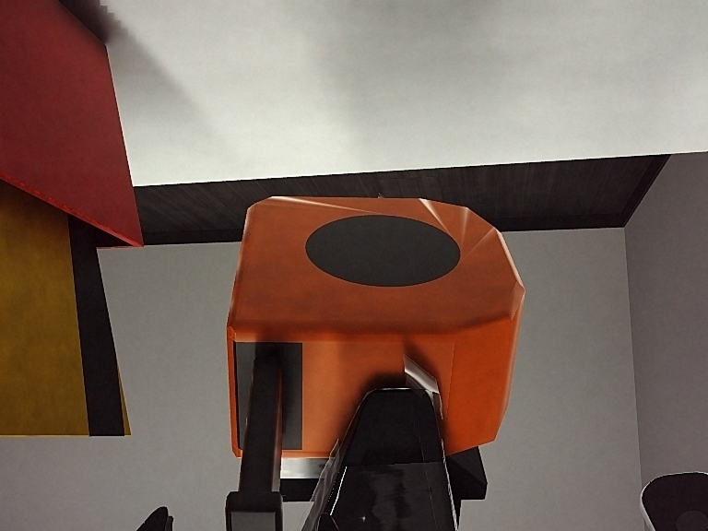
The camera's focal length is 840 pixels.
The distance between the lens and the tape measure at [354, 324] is 12cm.
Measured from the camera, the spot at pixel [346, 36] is 28cm away.
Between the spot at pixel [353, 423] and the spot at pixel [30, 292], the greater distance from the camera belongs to the spot at pixel [30, 292].
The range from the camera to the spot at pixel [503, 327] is 12cm.
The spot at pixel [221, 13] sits 26cm from the camera.
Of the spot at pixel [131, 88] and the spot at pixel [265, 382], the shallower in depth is the spot at pixel [265, 382].
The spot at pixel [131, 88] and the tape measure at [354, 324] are 23cm apart.
